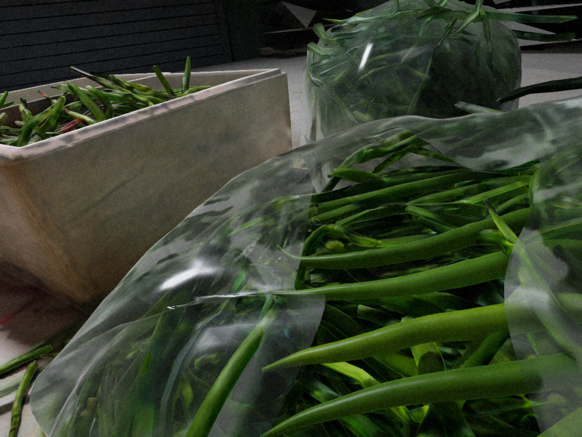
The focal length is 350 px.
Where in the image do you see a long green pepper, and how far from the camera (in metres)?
(460, 324), 0.155 metres

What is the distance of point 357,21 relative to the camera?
0.480 metres

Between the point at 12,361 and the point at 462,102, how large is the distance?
2.112 feet

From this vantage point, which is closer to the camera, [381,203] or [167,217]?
[381,203]

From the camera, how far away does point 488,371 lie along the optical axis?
13.8 centimetres

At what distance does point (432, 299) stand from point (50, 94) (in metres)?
1.394

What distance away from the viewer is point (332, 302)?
220 mm

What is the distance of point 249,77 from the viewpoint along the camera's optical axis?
0.740m

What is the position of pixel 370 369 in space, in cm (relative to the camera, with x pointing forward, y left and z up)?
(21.8, -5.0, -9.4)

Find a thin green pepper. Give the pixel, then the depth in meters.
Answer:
(485, 265), 0.173 meters

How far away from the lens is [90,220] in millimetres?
480

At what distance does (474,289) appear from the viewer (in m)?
0.253

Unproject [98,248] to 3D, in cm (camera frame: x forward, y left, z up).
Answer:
(49.6, 27.5, -4.3)

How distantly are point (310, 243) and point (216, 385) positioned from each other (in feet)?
0.337

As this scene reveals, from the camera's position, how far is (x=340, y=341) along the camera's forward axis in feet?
0.547

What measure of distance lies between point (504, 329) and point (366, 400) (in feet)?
0.220

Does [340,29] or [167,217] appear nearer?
[340,29]

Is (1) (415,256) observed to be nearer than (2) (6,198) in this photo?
Yes

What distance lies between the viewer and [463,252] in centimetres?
21.7
